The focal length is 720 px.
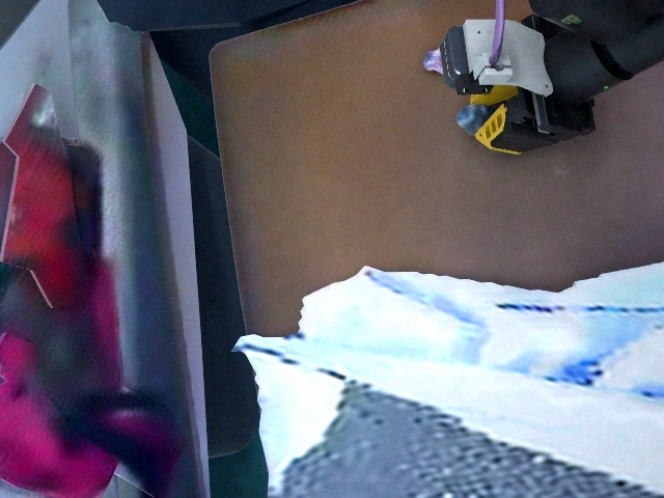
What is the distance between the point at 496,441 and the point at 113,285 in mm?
450

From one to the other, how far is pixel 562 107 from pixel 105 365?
1.756 feet

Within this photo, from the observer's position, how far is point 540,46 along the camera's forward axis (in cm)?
56.4

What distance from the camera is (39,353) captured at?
796 mm

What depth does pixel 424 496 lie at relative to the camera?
60.4 cm

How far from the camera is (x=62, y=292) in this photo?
2.625ft

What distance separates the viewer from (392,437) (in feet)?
2.057

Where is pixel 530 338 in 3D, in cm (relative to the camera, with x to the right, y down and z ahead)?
(15.9, 7.2, 58.4)

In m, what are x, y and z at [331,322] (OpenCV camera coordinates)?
(0.000, 0.067, 0.664)

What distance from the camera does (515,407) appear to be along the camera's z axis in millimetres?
579

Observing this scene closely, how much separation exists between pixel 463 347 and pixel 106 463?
40.0 centimetres

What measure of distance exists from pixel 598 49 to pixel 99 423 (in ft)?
2.001

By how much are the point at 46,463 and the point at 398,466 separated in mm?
386

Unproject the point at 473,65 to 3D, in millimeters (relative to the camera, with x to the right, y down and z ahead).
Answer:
(104, -134, 533)

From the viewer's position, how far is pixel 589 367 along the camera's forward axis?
22.25 inches

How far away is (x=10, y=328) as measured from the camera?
31.94 inches

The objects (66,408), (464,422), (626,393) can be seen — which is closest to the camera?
(626,393)

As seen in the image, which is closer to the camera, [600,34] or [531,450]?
[600,34]

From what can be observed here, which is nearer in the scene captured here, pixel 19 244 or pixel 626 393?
pixel 626 393

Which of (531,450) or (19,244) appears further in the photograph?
(19,244)

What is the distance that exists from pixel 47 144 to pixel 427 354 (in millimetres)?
495

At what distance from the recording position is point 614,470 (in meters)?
0.540

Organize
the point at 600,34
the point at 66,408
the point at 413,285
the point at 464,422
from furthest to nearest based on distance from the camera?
1. the point at 66,408
2. the point at 413,285
3. the point at 464,422
4. the point at 600,34
